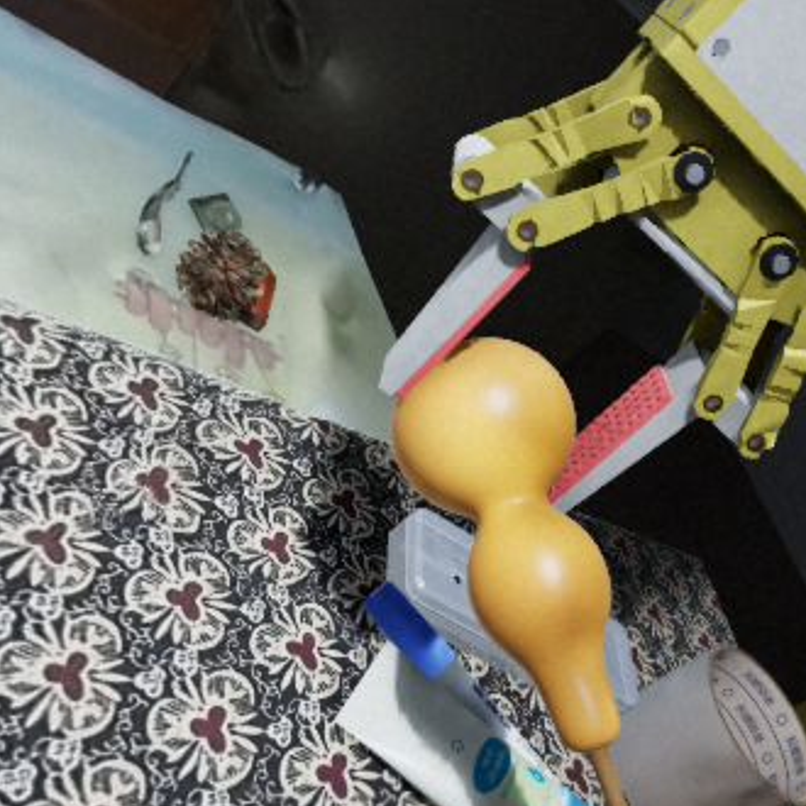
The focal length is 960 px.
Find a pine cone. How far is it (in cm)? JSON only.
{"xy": [221, 289], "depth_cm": 62.6}
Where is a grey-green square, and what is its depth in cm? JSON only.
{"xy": [218, 211], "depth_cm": 72.0}
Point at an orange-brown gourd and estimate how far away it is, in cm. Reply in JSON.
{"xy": [506, 438], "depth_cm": 27.4}
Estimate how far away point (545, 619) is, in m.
0.267
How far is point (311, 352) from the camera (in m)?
0.704
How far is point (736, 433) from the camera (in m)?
0.289
